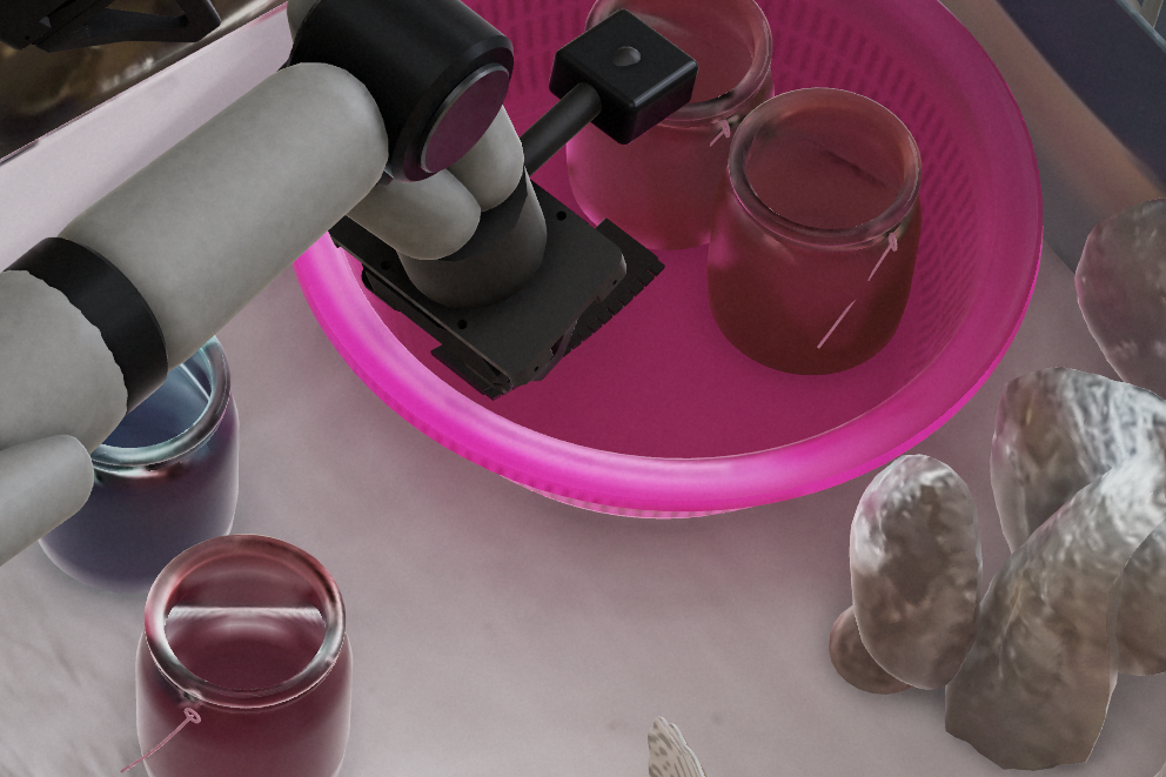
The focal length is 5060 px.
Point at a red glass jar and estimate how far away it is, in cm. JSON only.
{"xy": [822, 169], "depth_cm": 210.3}
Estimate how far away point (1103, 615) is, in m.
1.934
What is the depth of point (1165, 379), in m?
2.027
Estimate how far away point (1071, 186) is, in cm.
209.6
